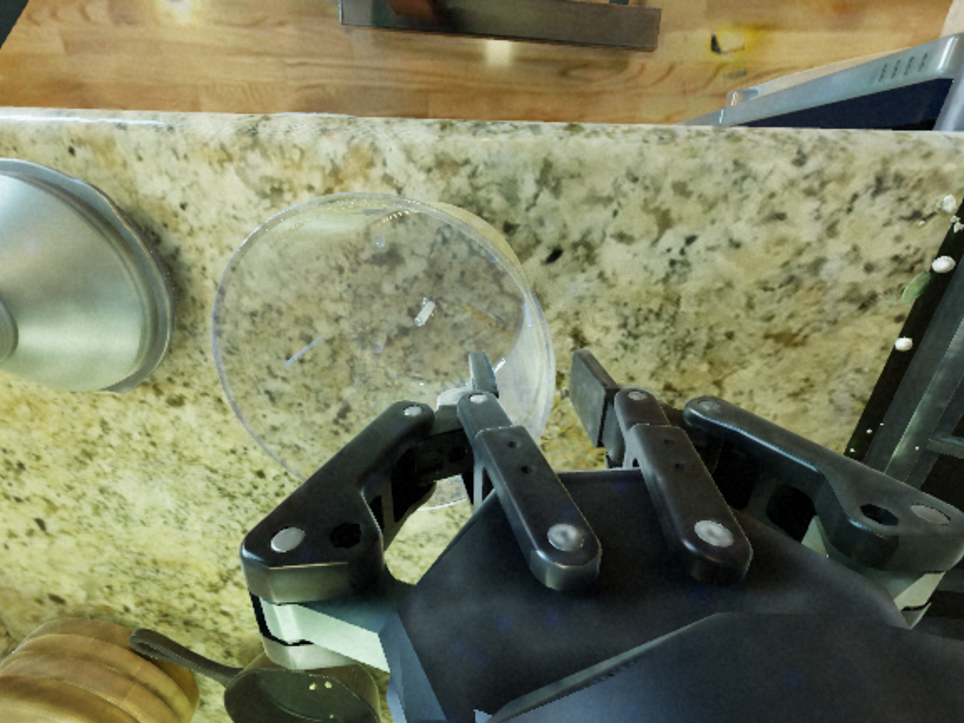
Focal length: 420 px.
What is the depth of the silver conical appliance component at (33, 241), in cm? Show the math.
Physical size ≈ 11.2 cm
Edge pixels: (10, 374), (47, 165)
Size in the image = sqrt((47 - 10)^2 + (374 - 165)^2) = 212 px
Distance from the camera = focal length * physical size / size in the image = 420 * 11.2 / 212 = 22.2 cm
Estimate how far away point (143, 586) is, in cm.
40.4
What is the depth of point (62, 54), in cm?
104.0
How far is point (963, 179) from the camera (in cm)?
21.0
